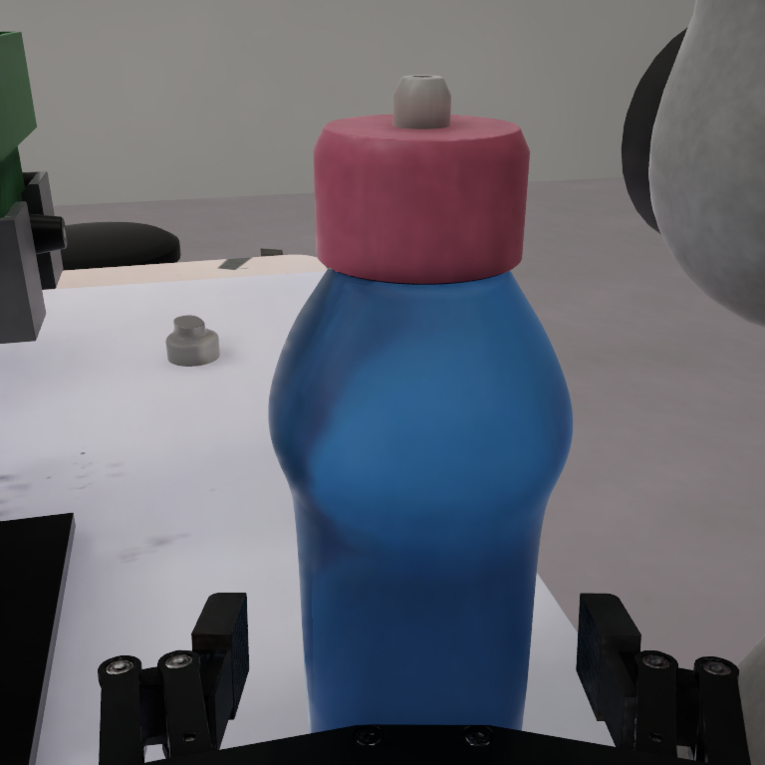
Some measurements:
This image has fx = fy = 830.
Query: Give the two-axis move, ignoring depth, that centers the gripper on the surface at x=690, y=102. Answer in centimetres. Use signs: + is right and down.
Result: [10.3, -12.5]
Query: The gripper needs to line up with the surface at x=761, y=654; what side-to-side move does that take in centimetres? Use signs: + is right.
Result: 22.1
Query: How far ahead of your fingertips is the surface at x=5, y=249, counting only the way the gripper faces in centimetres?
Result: 4.6
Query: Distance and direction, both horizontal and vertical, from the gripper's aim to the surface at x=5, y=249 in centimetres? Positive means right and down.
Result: [-10.0, -7.8]
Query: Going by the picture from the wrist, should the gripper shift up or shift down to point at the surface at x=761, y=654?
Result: down
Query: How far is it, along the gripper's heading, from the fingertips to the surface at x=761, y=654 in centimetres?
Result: 29.4
